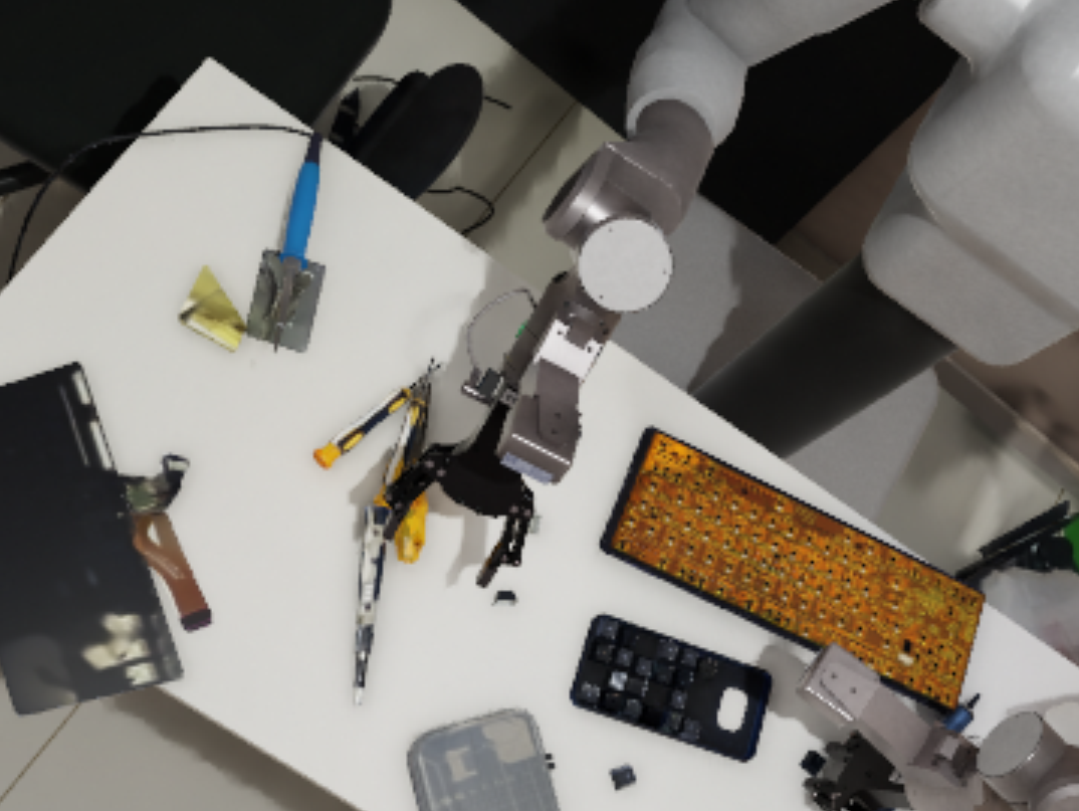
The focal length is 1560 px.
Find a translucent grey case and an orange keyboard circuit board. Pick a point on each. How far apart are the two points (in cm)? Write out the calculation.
Translucent grey case: at (510, 803), depth: about 120.3 cm
Orange keyboard circuit board: at (932, 622), depth: about 141.4 cm
Gap in the image plane: about 37.2 cm
Depth gap = 141.4 - 120.3 = 21.1 cm
Distance = sqrt(gap in the image plane^2 + depth gap^2) = sqrt(37.2^2 + 21.1^2) = 42.8 cm
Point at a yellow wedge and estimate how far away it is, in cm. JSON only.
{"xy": [215, 324], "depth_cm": 125.7}
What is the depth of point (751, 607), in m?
1.351
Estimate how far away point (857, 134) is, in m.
2.017
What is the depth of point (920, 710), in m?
1.407
